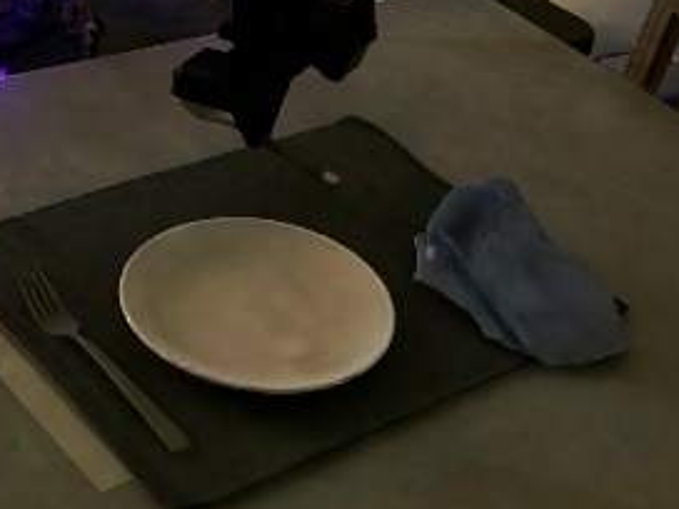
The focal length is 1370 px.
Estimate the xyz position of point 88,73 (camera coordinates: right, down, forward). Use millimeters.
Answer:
(-232, -168, 1256)

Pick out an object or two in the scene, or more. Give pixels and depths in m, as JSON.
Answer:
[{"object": "blue cloth napkin", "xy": [495, 285], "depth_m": 1.036}, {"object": "silver fork", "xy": [161, 422], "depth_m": 0.881}, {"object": "white plate", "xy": [228, 275], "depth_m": 1.017}]

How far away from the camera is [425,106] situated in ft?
4.283

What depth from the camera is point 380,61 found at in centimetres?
136.7

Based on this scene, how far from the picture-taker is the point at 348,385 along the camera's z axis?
3.119 feet

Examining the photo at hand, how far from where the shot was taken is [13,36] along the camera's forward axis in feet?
4.326

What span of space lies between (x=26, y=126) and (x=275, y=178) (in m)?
0.222

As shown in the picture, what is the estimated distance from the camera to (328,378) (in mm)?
926

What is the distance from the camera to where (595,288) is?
1.031 meters

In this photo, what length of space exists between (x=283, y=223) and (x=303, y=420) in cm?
19.5

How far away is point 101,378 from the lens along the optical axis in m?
0.913

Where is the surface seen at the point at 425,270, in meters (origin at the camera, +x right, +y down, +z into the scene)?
(0.064, 0.012, 1.047)

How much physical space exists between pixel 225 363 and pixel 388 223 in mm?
244

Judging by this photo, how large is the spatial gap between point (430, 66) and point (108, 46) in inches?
12.69

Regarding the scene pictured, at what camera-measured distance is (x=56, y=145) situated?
114.6 cm
